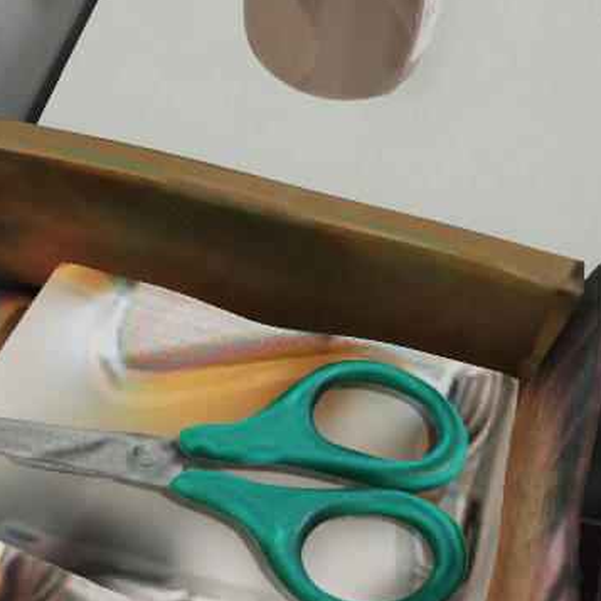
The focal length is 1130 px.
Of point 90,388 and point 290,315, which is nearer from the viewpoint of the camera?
point 90,388

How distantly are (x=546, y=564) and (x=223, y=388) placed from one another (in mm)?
85

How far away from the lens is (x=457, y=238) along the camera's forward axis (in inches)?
10.04

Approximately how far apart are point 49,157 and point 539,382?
126 mm

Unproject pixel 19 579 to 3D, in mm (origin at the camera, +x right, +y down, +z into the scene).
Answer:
(-58, 58, 231)

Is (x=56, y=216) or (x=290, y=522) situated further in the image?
(x=56, y=216)

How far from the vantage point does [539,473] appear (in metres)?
0.25

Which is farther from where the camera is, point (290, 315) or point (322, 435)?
point (290, 315)

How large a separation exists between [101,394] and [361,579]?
0.07m

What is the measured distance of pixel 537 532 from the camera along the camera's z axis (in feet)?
0.77

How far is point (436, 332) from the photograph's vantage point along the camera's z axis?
11.07 inches

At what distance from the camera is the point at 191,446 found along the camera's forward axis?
251 mm

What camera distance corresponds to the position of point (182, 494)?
24.8 centimetres

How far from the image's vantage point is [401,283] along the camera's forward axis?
267mm

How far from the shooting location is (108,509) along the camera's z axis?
9.79 inches

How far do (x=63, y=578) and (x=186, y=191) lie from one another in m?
0.09

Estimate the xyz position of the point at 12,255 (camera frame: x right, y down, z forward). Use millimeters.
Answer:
(-76, -12, 297)
